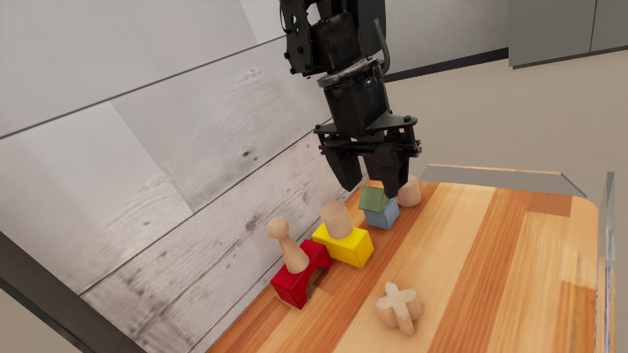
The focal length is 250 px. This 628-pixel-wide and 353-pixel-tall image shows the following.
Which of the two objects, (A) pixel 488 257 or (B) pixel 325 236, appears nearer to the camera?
(A) pixel 488 257

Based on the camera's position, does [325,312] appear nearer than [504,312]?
No

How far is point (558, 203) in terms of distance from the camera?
0.240m

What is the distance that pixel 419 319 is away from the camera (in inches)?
7.74

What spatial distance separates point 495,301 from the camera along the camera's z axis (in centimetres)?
18.9

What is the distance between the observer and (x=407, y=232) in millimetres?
277

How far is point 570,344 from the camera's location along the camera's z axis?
15.4 centimetres

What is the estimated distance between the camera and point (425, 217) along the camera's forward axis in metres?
0.286

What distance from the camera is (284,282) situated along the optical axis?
240 millimetres

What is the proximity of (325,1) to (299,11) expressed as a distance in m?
0.151

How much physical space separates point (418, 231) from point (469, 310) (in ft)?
0.305

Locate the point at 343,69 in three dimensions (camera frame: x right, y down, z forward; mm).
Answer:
(22, -79, 182)

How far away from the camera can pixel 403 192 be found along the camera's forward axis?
11.86 inches

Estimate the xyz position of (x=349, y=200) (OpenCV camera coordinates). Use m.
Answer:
(0.053, 0.036, 0.368)

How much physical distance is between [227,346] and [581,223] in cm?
33.8

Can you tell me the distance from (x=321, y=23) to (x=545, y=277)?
250mm

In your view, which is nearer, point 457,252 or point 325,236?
point 457,252
